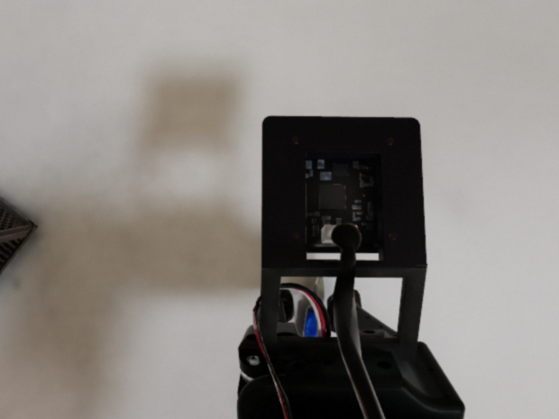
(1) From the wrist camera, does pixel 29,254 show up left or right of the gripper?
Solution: My answer: left.
